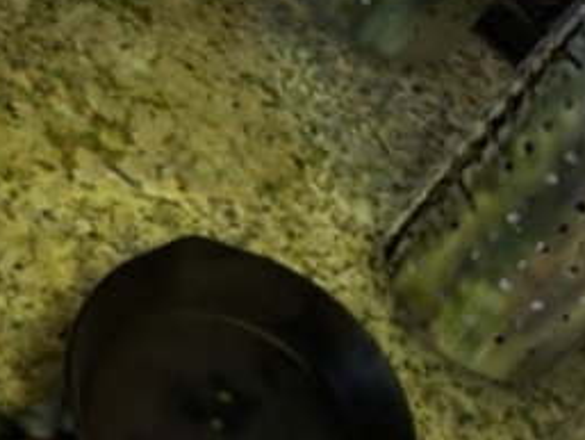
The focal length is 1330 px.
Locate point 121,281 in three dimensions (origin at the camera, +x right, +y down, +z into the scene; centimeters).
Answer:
(-7.0, 2.5, 55.7)

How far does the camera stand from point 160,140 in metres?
0.663

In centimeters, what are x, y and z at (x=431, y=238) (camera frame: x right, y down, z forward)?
(6.8, 0.9, 64.8)

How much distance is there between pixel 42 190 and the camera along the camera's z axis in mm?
605

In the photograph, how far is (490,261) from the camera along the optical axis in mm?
624

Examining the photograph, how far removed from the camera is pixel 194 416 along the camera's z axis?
22.14 inches

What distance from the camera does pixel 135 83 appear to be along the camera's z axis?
68.0 centimetres

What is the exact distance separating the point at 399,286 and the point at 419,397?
0.059 metres

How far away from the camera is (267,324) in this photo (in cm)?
60.9

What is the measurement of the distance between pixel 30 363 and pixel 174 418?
62 millimetres

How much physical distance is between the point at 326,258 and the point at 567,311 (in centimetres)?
12.3

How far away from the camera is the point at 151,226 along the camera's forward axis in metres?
0.624

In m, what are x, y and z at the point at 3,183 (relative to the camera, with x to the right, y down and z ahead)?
(-0.127, -0.016, 0.596)

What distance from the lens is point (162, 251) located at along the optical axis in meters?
0.572

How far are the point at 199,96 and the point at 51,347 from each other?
19.1 cm

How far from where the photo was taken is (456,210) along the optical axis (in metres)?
0.634
